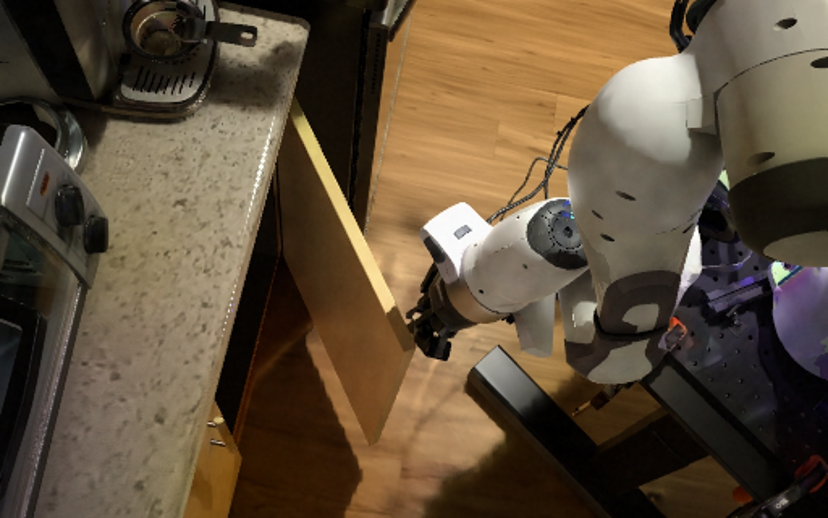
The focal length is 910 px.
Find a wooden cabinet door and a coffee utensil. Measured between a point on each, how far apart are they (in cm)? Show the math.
Wooden cabinet door: at (338, 301), depth ≈ 134.5 cm
Coffee utensil: at (160, 31), depth ≈ 100.7 cm
Offset in the image plane ≈ 35.8 cm
Depth offset = 134.5 − 100.7 = 33.8 cm
Straight-line distance = √(offset in the image plane² + depth offset²) = √(35.8² + 33.8²) = 49.2 cm
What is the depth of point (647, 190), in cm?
60.9
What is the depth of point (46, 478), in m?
0.844
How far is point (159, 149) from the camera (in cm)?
97.9
